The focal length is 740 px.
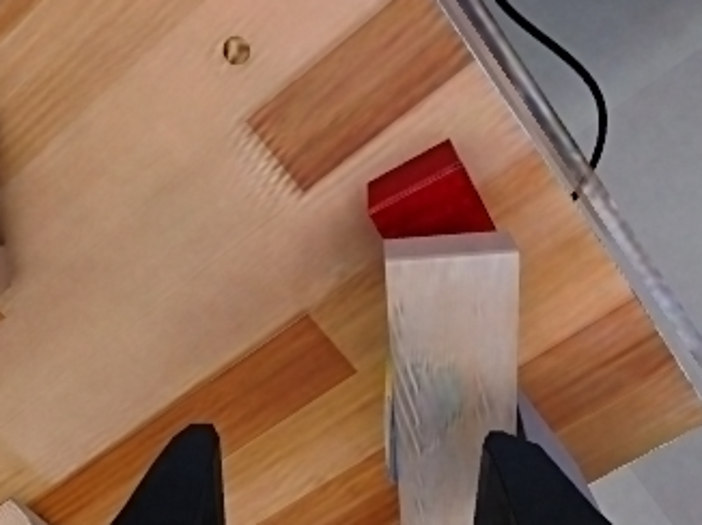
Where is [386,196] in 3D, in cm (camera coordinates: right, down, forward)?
(0.9, -1.8, 20.5)

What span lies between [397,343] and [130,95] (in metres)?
0.116

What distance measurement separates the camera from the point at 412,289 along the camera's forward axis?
6.41 inches

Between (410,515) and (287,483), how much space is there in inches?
3.83

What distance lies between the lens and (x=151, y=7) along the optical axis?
0.213 meters

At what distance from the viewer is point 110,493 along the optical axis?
276mm

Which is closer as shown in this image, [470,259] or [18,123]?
[470,259]

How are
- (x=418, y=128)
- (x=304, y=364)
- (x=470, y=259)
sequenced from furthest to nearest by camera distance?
(x=304, y=364)
(x=418, y=128)
(x=470, y=259)

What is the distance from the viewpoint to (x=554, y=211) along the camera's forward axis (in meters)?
0.233

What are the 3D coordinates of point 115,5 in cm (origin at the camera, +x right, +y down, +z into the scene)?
(-6.7, -7.3, 21.3)

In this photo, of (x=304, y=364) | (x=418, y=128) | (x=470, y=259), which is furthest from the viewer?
(x=304, y=364)

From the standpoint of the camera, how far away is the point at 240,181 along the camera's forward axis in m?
0.231

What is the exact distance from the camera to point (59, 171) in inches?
9.08

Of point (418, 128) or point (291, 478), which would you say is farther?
point (291, 478)

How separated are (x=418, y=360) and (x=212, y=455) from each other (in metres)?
0.054

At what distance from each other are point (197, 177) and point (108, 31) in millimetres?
48

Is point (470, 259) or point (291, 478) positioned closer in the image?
point (470, 259)

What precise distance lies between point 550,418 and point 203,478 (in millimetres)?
162

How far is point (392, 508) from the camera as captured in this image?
276 mm

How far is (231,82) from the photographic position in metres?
0.220

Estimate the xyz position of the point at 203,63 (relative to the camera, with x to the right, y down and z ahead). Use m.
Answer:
(-0.043, -0.058, 0.218)

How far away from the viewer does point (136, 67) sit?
0.719ft

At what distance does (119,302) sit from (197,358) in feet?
0.107
